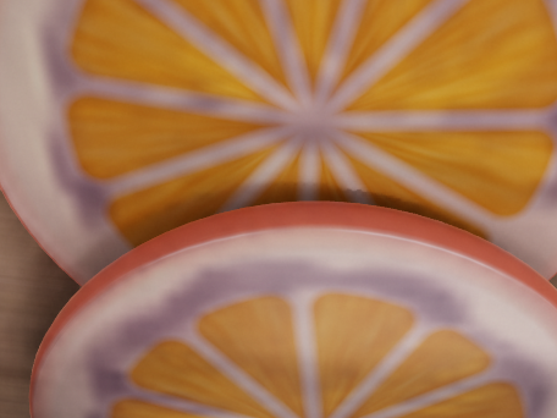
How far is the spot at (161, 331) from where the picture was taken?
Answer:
2.7 inches
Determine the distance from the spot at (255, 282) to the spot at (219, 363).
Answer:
0.4 inches
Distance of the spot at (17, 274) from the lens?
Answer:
3.1 inches
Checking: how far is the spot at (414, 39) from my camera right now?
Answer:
2.4 inches
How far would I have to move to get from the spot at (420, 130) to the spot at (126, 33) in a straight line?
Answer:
1.0 inches
